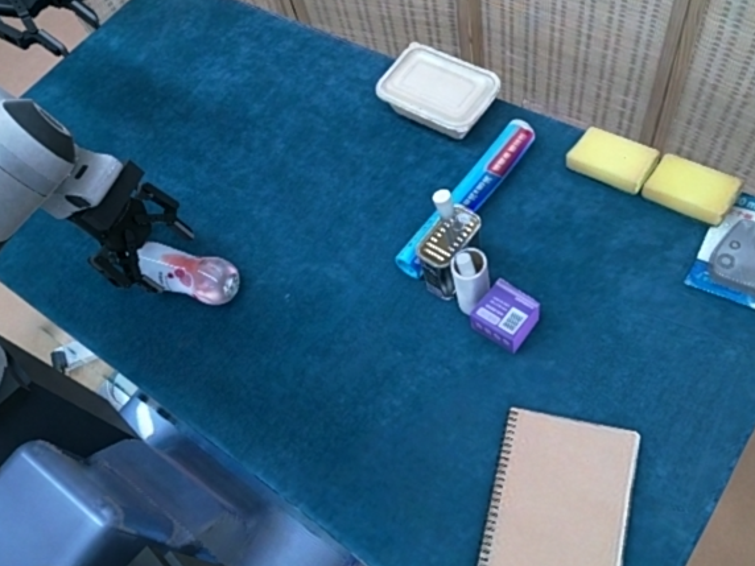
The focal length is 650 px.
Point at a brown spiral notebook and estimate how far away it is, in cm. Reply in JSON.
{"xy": [549, 546], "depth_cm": 73.4}
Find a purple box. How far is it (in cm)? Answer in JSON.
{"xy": [515, 314], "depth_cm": 83.5}
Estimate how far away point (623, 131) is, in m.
1.486
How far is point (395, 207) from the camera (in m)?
1.001
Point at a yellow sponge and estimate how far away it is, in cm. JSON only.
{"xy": [681, 197], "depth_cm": 89.0}
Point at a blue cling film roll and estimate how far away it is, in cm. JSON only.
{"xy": [515, 143], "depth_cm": 97.3}
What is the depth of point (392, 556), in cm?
76.6
